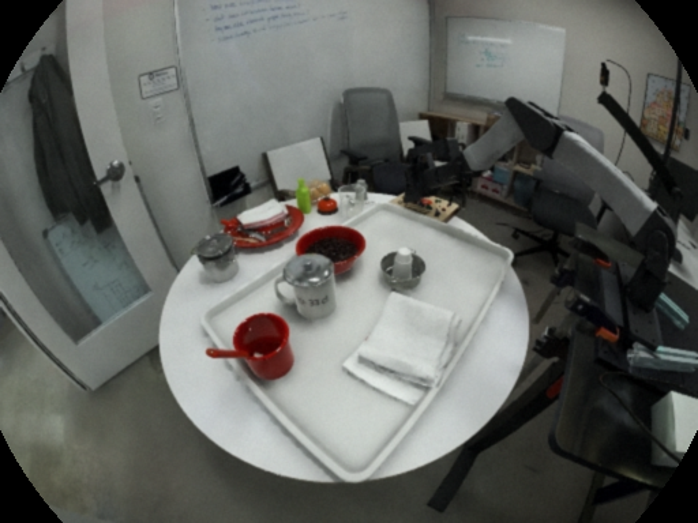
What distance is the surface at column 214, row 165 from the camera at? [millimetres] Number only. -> 1284
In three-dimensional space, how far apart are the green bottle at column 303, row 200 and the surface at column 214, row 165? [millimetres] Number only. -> 822
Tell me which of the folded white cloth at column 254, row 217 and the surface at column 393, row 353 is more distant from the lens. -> folded white cloth at column 254, row 217
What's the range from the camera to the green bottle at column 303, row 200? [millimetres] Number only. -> 830
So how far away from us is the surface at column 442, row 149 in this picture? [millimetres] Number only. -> 629
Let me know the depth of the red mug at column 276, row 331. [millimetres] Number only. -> 441
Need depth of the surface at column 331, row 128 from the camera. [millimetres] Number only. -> 1773
